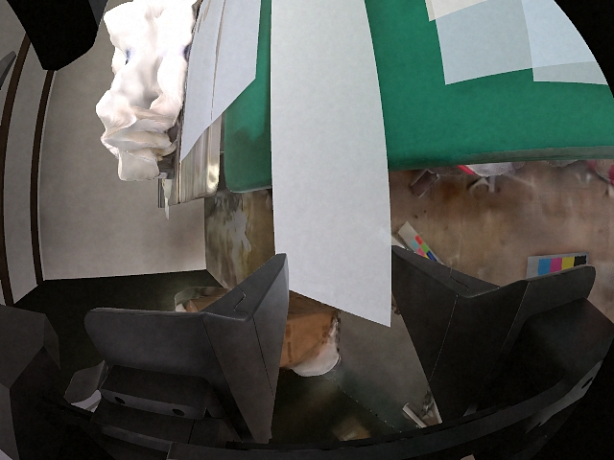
1. Guess how far the thin flat sheet at (323,243) is from the lens. Measure in meters. No need to be exact.
Around 0.13 metres
2. Depth difference? the point at (396,375) vs. the point at (404,36). Measure in meters. No need to be exact.
Around 0.95 metres
3. Report the depth value at the point at (115,97). Measure in meters. No need to be exact.
Around 0.53 metres
4. Depth of the point at (171,403) from the viewer in meters? No need to be exact.
Around 0.04 metres
5. What is the distance between the camera and the point at (299,397) in meters? No need to be exact.
Around 1.33 metres
